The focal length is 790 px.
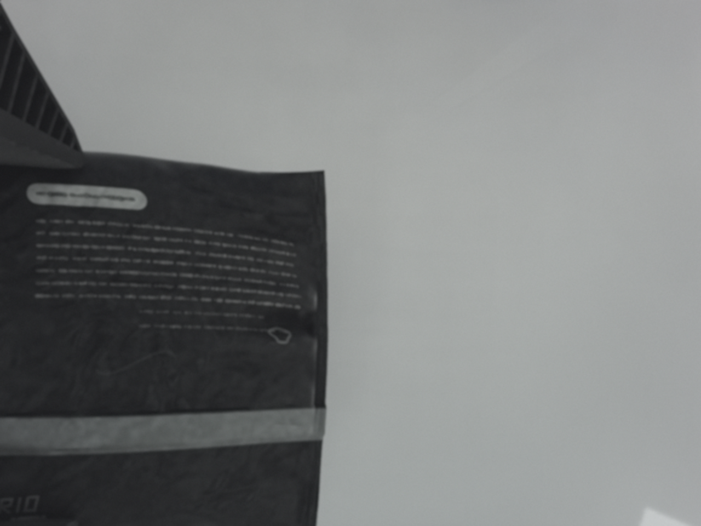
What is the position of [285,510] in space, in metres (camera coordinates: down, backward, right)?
(0.057, -0.180, -0.015)

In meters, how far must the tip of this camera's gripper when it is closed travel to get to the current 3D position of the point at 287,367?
0.05

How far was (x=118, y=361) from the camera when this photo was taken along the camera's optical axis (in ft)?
0.53

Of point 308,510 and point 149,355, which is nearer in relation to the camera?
point 149,355

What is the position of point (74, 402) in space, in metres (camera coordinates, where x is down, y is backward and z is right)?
(0.028, -0.159, -0.056)

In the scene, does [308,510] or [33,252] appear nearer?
[33,252]

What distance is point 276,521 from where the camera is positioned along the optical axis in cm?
18.0

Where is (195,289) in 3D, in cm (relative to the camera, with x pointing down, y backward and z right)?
(0.6, -17.1, -3.4)

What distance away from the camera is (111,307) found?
0.16 m

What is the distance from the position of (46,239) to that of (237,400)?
5.3 cm

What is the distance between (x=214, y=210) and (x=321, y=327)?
1.61 inches

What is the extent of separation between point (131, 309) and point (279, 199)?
0.04 metres

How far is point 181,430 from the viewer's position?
0.17m

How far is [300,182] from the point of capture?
0.19 meters

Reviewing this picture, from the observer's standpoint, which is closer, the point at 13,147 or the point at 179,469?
the point at 13,147

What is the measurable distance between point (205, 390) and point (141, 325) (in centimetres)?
2.0

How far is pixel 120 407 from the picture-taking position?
0.16m

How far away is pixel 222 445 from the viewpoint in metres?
0.17

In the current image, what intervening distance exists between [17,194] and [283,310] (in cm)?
6.3

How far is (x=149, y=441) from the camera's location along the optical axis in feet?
0.54

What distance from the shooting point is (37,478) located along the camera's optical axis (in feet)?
0.52

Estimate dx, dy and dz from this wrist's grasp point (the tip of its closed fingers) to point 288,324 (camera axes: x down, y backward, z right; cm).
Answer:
(-0.3, -0.5, 5.0)

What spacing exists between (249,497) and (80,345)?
0.166ft

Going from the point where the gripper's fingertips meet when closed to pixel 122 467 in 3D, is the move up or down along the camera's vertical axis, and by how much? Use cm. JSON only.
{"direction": "down", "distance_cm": 2.5}
